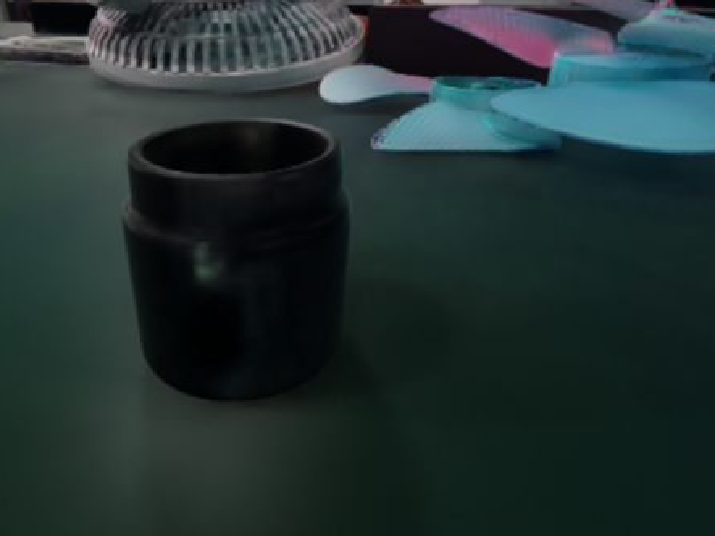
**Question:** Depth estimate for the black small cup at (246, 310), please. [meters] Leave out the unit.
**Answer:** 0.067

**Question:** Could you tell me how far apart the black small cup at (246, 310) and the plastic fan blades at (449, 126) really are, in meters? Leave out the unit.
**Answer:** 0.175

**Question:** the depth at the spot at pixel (367, 338), in meters? Leave out the unit.
**Answer:** 0.093

**Question:** Please report the distance between the lens and the plastic fan blades at (449, 126). [meters] Leave out the unit.
**Answer:** 0.218

**Question:** From this vantage point, how far off is the spot at pixel (131, 435), in meters? Leave out the unit.
**Answer:** 0.068

**Question:** What's the distance to the spot at pixel (586, 204) from the camera position, in meters? Leave out the unit.
**Answer:** 0.161

